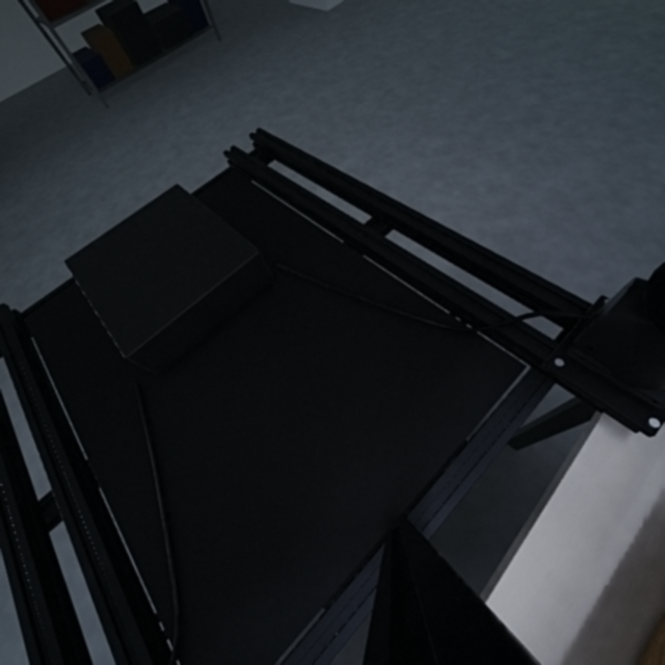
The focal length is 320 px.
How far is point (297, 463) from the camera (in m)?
0.386
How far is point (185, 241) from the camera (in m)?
0.501
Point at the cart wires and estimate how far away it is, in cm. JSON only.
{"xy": [177, 639], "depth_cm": 31.8}
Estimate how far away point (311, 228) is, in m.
0.568
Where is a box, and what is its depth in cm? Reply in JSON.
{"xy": [177, 240], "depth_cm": 50.6}
